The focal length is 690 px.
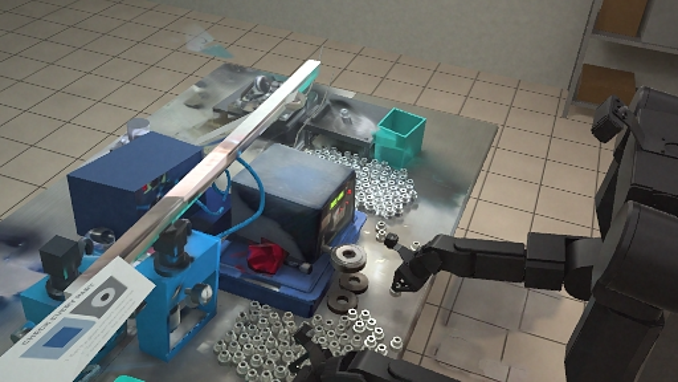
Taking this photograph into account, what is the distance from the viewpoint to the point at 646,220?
874mm

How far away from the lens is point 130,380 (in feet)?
4.230

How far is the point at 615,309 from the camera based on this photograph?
91.7 centimetres

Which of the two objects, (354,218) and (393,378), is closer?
(393,378)

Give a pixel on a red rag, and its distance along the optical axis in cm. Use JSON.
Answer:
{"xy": [258, 259], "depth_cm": 162.5}

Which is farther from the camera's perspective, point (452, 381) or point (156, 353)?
point (156, 353)

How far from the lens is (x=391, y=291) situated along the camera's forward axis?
5.458 feet

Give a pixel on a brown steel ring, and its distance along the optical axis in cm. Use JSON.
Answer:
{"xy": [337, 295], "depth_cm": 168.2}

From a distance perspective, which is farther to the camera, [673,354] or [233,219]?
[233,219]

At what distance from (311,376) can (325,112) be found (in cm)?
127.6

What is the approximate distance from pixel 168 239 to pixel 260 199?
1.167ft

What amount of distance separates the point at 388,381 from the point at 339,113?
132.2 cm

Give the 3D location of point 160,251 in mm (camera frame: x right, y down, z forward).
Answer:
(-351, 119, 1360)

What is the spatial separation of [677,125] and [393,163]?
1.154m

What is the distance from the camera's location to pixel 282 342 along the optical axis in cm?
152.7

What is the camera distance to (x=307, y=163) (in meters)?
1.744

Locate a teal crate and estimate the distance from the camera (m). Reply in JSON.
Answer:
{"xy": [397, 139], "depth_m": 2.163}

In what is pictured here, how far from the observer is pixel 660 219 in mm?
878

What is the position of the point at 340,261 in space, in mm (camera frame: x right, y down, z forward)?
(5, 169, 1646)

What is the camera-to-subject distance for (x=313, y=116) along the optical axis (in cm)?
219.7
